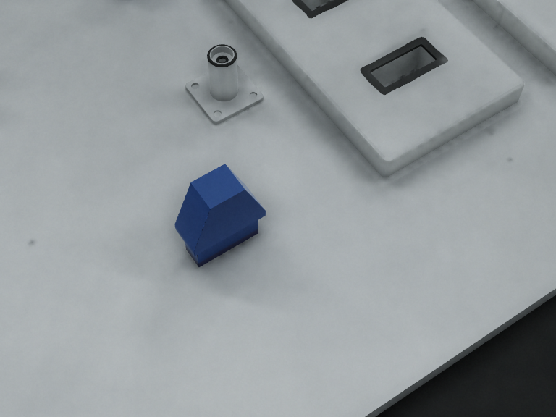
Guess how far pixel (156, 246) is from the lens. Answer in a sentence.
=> I'd estimate 222 mm.
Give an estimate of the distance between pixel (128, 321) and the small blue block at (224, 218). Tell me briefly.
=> About 36 mm apart.
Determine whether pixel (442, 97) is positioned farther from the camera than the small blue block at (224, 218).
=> yes
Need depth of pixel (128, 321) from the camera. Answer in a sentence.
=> I'd estimate 211 mm.
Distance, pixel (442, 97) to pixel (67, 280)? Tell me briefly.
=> Looks like 115 mm.
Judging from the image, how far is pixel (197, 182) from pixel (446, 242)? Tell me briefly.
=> roughly 69 mm
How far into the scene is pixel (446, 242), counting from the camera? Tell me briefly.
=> Roughly 224 mm.
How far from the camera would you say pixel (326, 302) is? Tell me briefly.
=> Approximately 214 mm.
